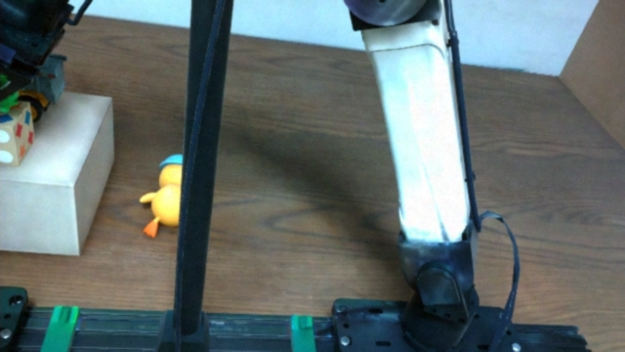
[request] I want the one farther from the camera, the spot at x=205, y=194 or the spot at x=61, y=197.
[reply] the spot at x=61, y=197
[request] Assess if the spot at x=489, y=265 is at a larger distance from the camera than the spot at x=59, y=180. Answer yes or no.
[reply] yes
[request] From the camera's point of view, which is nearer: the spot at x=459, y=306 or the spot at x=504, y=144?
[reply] the spot at x=459, y=306
